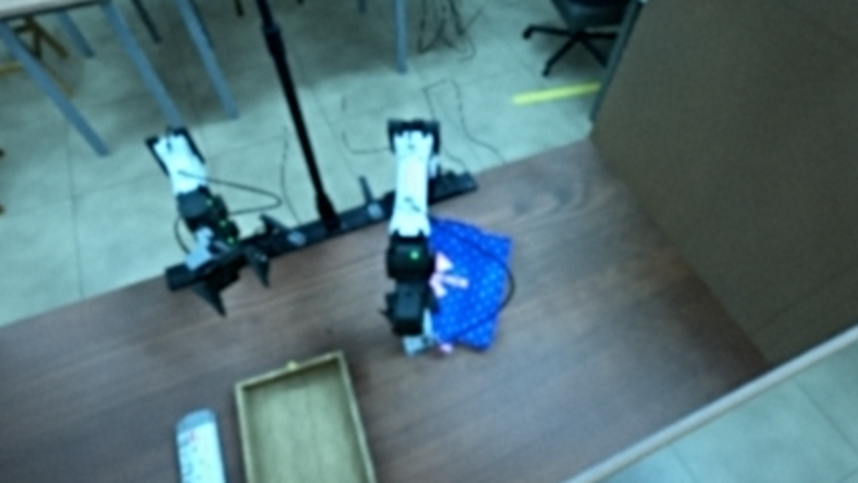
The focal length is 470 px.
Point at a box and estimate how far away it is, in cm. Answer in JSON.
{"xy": [297, 422], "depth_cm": 96.3}
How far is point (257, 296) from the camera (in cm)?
111.3
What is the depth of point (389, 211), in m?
1.241
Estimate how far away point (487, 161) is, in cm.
237.0
